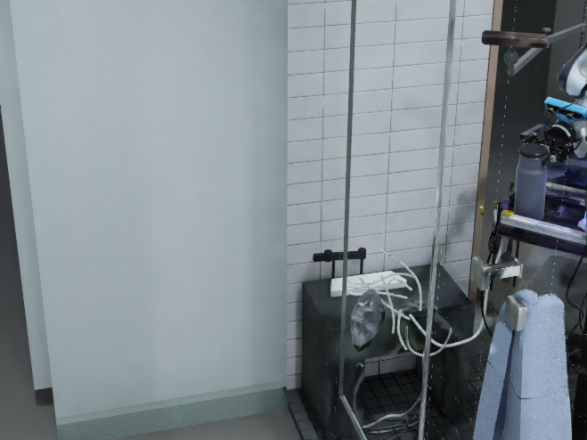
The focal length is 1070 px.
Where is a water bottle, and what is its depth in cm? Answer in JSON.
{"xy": [535, 180], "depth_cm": 291.9}
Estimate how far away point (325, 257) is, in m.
3.547
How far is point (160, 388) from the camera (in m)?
3.679
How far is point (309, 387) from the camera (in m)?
3.657
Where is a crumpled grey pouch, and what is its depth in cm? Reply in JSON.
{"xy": [361, 332], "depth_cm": 316.6}
